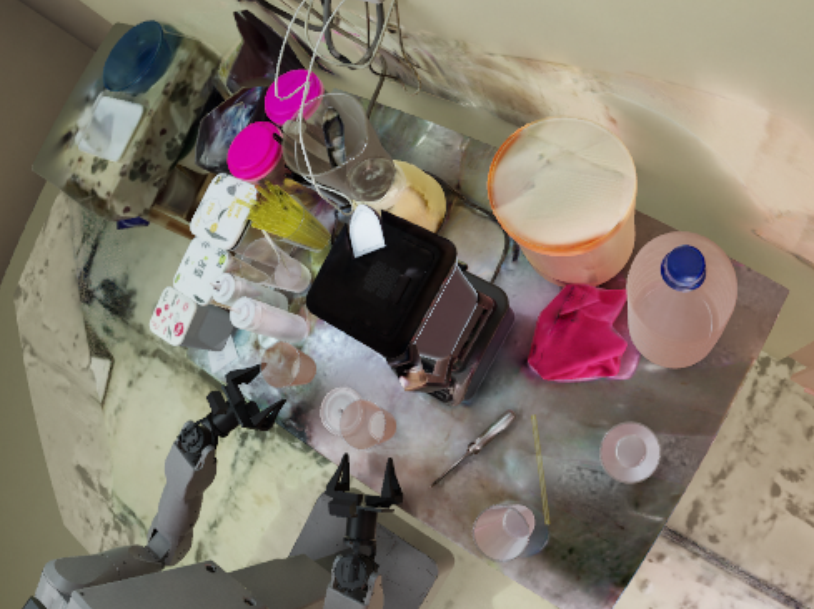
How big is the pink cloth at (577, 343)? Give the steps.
Physical size ≈ 16.9 cm
Edge pixels: (577, 284), (577, 378)
Size in the image = 378 - 284 = 94 px
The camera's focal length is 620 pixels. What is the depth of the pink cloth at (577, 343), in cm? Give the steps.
Depth = focal length × physical size / size in the image = 620 × 16.9 / 94 = 111.5 cm
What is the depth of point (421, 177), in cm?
112.5
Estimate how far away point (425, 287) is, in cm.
73.8
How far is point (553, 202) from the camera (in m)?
0.889
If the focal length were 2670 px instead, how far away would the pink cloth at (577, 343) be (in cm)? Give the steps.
Depth = focal length × physical size / size in the image = 2670 × 16.9 / 94 = 480.0 cm
